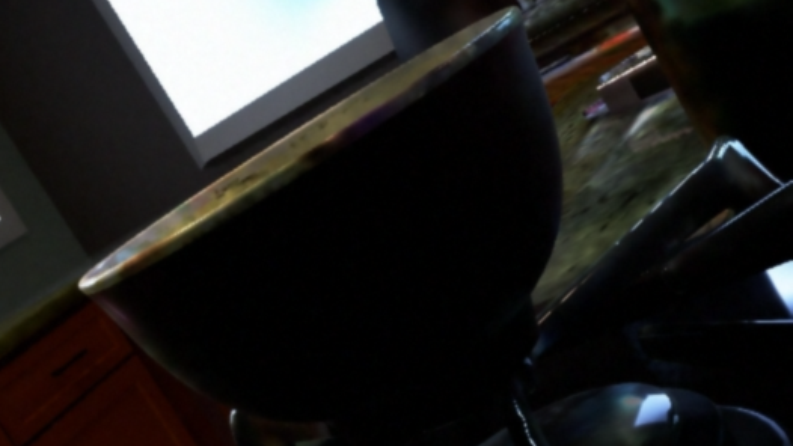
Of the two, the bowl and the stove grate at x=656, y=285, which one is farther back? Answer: It would be the stove grate.
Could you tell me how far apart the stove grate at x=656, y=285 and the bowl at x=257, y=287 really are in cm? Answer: roughly 17.1 centimeters
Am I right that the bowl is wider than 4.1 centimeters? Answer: yes
